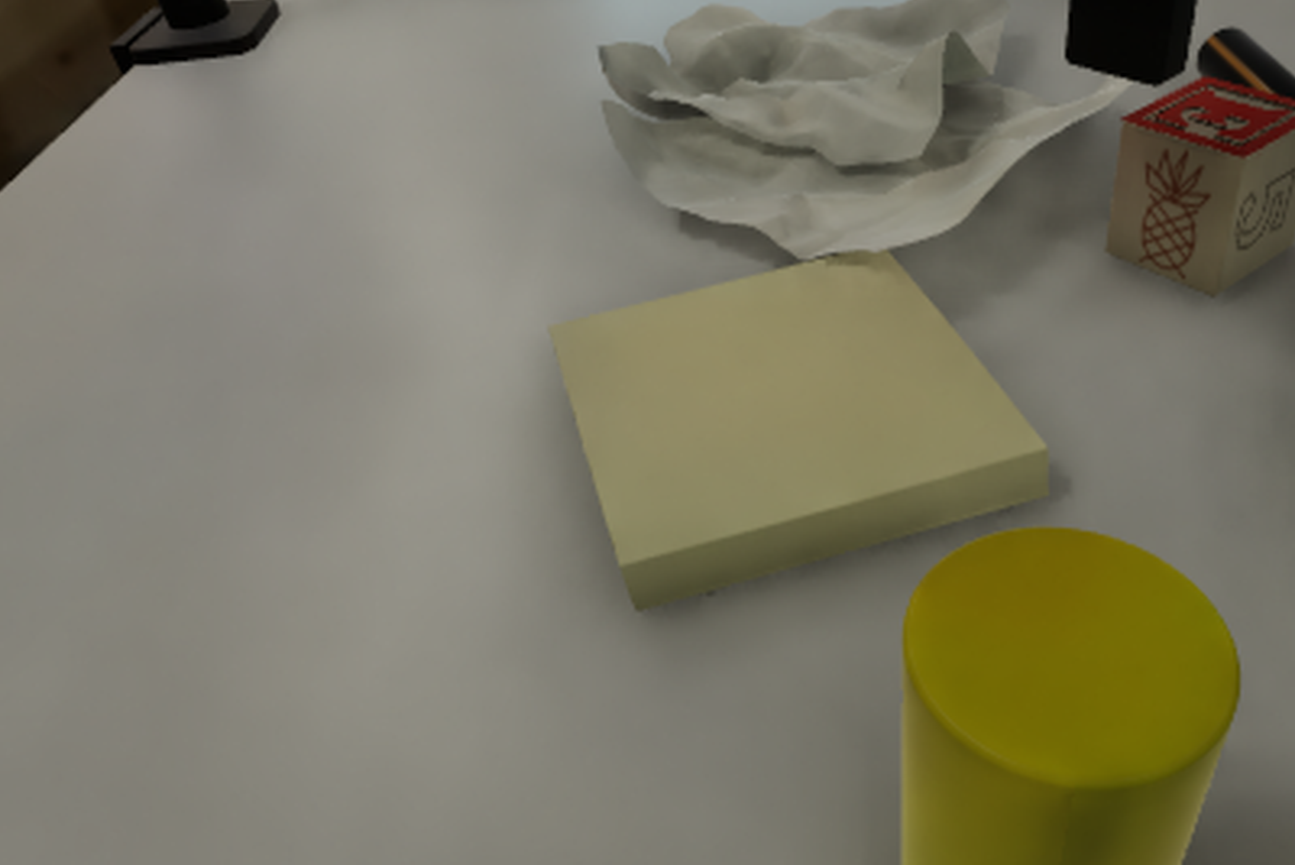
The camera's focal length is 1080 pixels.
Quick one: depth of the letter block @ (1222,157)? I need it in m. No need to be exact. Answer: 0.21 m.
How wide is the pale yellow sticky notes from the gripper's point of view? I need it in m. No need to be exact. Answer: 0.08 m.
Please tell me the depth of the pale yellow sticky notes as seen from the camera. I need it in m. No need to be exact. Answer: 0.19 m.
